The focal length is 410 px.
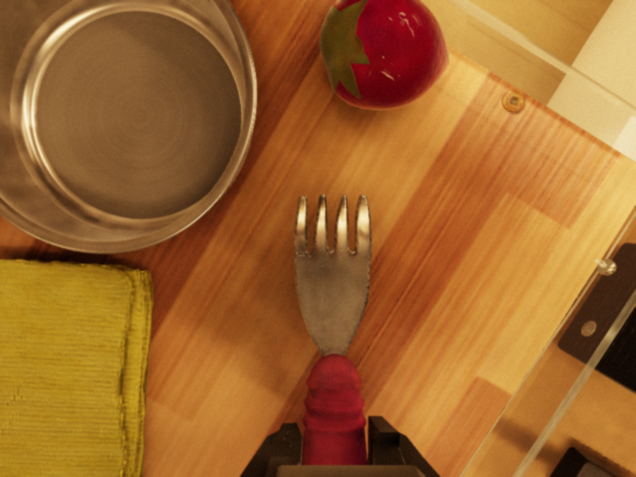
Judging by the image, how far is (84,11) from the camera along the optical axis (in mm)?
151

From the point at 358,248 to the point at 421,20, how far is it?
0.071 metres

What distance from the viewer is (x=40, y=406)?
0.513ft

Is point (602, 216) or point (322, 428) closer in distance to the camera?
point (322, 428)

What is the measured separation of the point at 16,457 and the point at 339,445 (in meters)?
0.130

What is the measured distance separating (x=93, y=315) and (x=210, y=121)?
0.282 feet

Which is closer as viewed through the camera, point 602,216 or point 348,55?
point 348,55

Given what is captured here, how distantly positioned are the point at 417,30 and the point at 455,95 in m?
0.045

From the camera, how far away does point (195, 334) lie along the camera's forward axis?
162mm

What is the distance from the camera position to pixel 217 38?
0.152 meters

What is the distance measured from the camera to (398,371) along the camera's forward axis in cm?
16.4

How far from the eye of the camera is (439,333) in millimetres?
163

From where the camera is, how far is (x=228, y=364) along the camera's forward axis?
0.536 feet

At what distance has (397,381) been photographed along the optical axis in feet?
0.538

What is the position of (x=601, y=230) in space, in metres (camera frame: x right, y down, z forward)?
(0.112, -0.003, 0.160)

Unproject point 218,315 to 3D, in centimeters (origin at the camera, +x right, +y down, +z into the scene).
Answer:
(-4.0, 3.1, 16.2)
